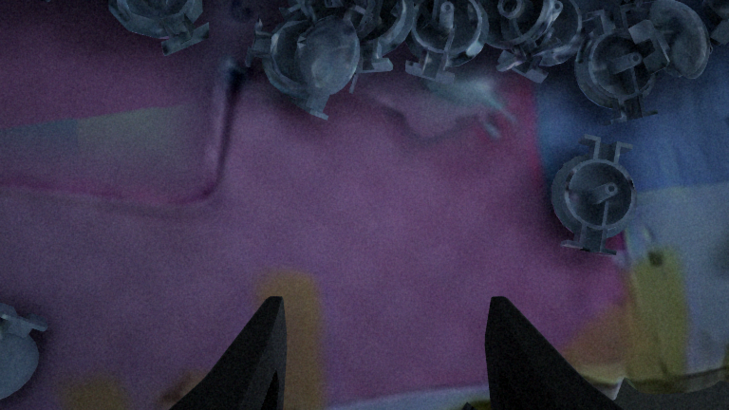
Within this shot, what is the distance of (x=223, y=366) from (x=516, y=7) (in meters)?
0.129

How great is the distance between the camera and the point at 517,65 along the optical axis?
0.185 meters

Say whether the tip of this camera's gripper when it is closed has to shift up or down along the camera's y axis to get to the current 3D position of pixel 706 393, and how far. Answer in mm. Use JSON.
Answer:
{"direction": "down", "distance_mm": 233}

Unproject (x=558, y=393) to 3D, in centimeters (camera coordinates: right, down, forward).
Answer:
(2.9, 2.8, 9.6)

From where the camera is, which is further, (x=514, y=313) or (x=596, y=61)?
(x=596, y=61)

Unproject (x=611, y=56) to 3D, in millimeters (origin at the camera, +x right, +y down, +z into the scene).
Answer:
(72, -43, 189)

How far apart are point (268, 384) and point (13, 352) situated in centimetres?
9.8

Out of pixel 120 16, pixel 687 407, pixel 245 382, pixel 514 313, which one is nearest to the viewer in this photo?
pixel 245 382

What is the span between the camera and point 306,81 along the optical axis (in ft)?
0.595

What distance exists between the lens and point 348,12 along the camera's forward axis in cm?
17.9

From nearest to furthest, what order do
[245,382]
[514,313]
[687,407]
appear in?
[245,382] → [514,313] → [687,407]

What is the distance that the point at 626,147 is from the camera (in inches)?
7.19

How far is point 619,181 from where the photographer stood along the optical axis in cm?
18.5

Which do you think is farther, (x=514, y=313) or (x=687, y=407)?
(x=687, y=407)

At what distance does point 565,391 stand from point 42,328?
145mm

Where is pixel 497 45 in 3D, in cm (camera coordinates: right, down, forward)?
(3.7, -4.5, 18.2)

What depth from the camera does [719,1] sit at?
17.9cm

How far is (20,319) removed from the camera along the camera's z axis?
0.575ft

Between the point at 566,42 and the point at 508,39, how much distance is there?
0.68 inches

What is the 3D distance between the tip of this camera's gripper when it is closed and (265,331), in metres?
0.031

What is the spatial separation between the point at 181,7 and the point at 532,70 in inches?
3.87

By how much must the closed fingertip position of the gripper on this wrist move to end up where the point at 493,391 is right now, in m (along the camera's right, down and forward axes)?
(0.021, 0.014, -0.006)

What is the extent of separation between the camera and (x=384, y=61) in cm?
17.8

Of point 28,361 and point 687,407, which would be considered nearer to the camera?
point 28,361

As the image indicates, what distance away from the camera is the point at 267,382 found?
4.47 inches

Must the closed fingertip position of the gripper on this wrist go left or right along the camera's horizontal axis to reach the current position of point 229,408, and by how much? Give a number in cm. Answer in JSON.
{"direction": "left", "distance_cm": 2.4}
